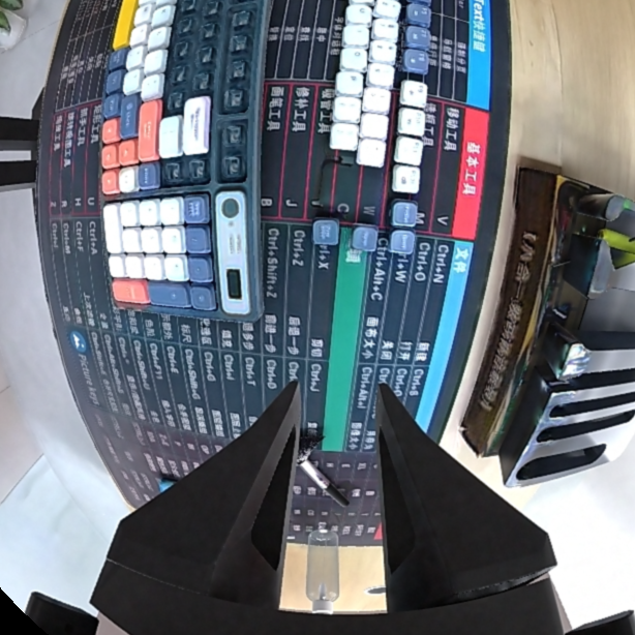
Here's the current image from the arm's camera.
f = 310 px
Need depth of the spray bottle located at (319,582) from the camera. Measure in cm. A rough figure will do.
27 cm
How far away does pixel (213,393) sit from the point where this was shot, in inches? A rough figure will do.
10 in
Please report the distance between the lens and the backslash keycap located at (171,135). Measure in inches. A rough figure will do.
6 in
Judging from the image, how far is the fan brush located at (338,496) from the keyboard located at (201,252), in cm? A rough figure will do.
27 cm
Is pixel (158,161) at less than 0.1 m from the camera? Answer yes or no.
No
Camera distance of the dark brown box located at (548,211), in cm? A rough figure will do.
15 cm
